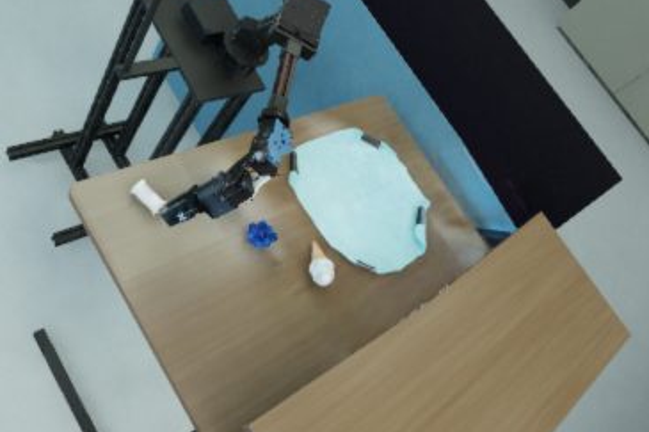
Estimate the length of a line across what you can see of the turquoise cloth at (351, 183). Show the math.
True span ≈ 31.0 cm
Endpoints: (319, 138), (408, 264)
Span in pixels = √((408 − 319)² + (264 − 138)²) = 154 px
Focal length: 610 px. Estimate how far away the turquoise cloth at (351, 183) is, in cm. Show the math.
Depth = focal length × true span / span in pixels = 610 × 31.0 / 154 = 122.8 cm
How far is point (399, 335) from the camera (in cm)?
93.0
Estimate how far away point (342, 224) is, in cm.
116.0
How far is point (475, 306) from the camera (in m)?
1.044
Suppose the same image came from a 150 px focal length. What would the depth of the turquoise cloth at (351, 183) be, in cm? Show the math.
Depth = focal length × true span / span in pixels = 150 × 31.0 / 154 = 30.2 cm
